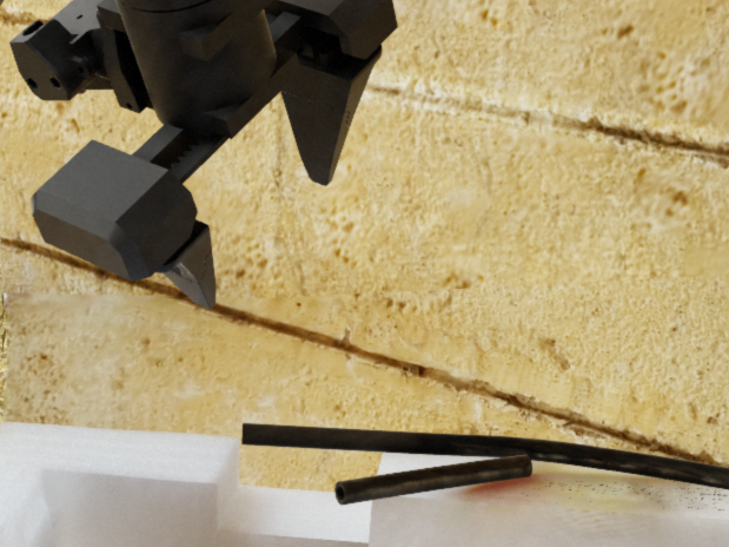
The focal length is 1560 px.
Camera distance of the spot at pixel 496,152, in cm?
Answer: 108.8
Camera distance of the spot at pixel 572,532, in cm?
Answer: 77.2
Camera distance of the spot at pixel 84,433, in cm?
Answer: 83.7
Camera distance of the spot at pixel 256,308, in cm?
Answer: 126.2
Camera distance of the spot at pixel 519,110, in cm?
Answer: 107.1
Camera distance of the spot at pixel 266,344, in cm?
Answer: 126.1
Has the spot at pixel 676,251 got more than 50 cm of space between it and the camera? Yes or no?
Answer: Yes.
